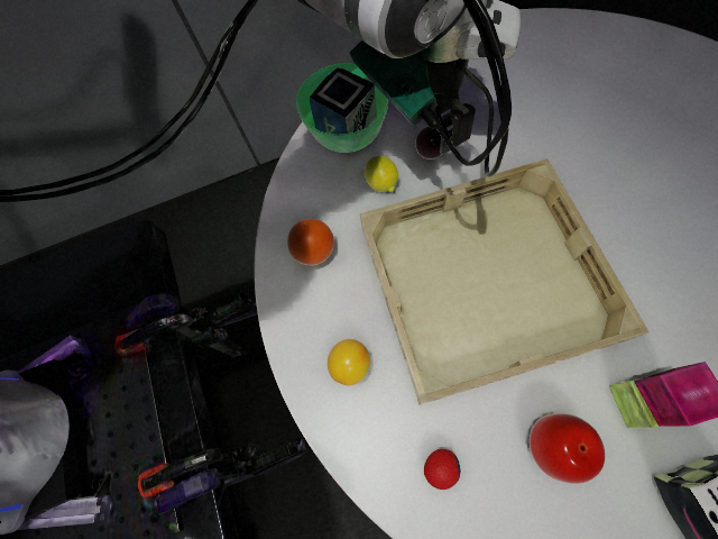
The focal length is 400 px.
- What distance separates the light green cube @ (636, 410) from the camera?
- 483 millimeters.
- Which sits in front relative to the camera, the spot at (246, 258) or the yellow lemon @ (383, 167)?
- The yellow lemon @ (383, 167).
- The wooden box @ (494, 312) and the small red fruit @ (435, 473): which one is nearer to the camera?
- The small red fruit.
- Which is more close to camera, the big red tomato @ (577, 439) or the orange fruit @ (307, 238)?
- The big red tomato.
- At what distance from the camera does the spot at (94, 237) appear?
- 1574 millimeters.
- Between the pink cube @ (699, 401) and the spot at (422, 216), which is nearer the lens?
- The pink cube @ (699, 401).
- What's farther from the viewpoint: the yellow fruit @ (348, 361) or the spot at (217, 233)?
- The spot at (217, 233).
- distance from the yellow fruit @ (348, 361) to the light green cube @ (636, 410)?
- 357 millimeters.
